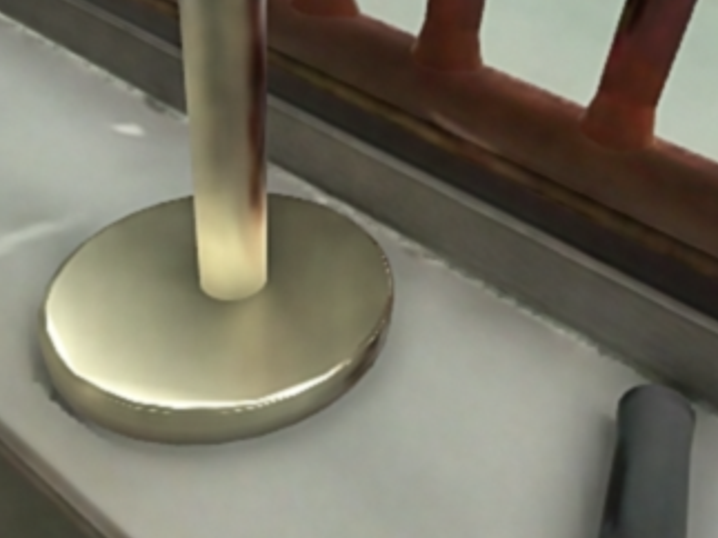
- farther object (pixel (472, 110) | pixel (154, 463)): pixel (472, 110)
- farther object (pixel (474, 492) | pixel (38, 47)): pixel (38, 47)
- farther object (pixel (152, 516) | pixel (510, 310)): pixel (510, 310)
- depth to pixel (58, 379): 125 millimetres
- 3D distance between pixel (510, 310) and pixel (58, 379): 87 millimetres
